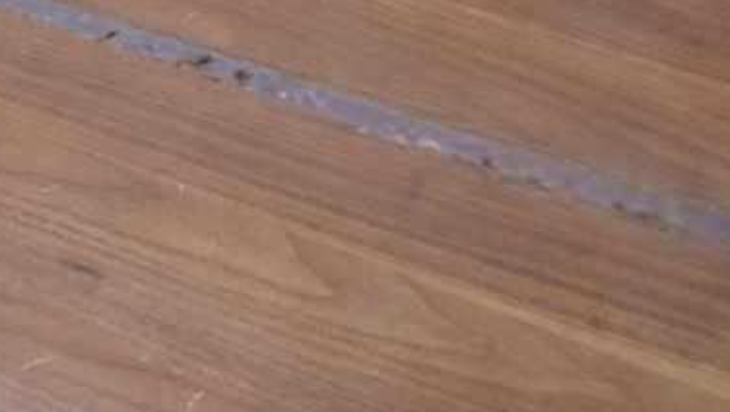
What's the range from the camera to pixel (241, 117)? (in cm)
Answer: I'd estimate 37 cm.
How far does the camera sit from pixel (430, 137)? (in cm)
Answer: Maybe 38 cm.
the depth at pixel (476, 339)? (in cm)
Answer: Roughly 33 cm from the viewpoint.
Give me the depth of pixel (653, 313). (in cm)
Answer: I'd say 34 cm.
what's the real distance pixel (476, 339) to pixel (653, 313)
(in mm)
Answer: Roughly 83 mm.
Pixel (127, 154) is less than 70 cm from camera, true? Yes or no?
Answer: yes
